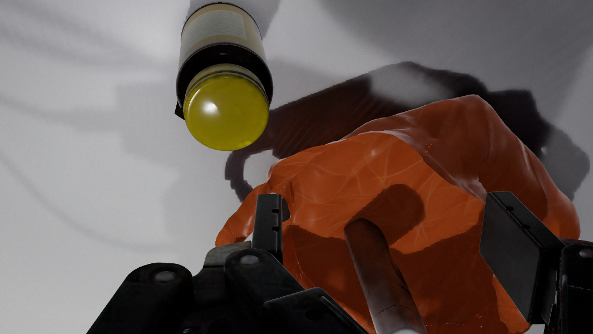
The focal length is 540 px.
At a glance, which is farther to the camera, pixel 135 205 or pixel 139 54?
pixel 135 205

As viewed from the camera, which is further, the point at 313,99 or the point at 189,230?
the point at 189,230

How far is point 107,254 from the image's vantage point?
0.420m

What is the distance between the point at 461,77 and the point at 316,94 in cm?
10.2

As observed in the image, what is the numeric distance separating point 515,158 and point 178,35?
24.1 centimetres

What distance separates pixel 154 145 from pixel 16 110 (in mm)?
90

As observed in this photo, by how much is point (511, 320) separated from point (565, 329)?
271 millimetres

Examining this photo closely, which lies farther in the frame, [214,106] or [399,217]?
[399,217]

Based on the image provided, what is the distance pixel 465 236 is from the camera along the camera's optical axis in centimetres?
46.2

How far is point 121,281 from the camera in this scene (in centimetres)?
43.7

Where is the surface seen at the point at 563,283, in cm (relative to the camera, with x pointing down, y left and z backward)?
(2.2, -5.0, -10.2)

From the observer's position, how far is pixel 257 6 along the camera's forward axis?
337 millimetres

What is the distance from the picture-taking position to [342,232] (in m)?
0.440

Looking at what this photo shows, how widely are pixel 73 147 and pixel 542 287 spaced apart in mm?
320

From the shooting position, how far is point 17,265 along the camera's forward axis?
1.358ft

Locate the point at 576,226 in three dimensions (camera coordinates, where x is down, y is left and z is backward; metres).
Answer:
(0.045, -0.214, -0.421)

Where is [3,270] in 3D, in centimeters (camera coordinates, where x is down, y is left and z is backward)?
(8.0, 22.8, -41.4)

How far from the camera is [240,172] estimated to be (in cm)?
39.8

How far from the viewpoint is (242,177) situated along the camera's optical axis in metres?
0.401

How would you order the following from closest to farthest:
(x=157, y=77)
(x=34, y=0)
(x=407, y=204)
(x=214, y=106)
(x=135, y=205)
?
(x=214, y=106)
(x=34, y=0)
(x=157, y=77)
(x=135, y=205)
(x=407, y=204)

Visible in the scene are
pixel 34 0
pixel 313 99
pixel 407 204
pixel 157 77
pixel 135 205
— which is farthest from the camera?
pixel 407 204

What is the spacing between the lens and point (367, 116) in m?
0.388

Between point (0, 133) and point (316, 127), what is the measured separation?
212 millimetres
